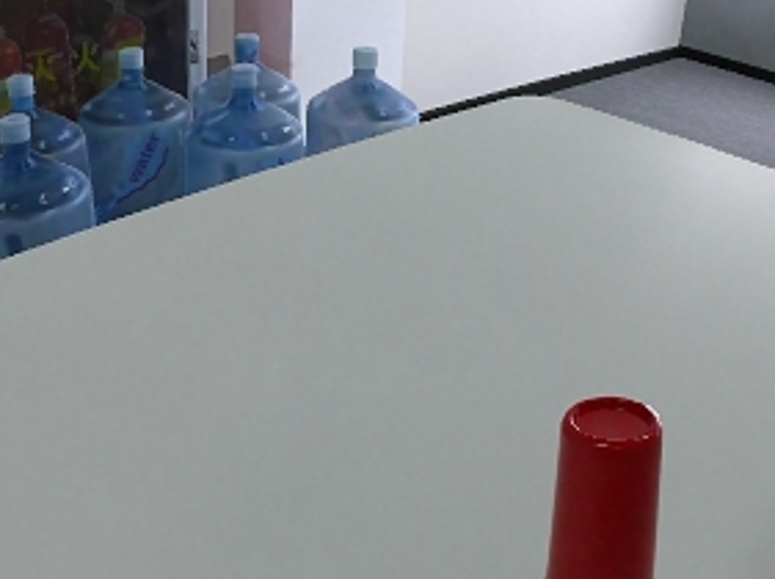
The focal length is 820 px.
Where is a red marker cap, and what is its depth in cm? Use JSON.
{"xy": [619, 541], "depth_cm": 7.6}
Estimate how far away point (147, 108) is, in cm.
169.0
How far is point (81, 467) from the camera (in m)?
0.26
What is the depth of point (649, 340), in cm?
38.2
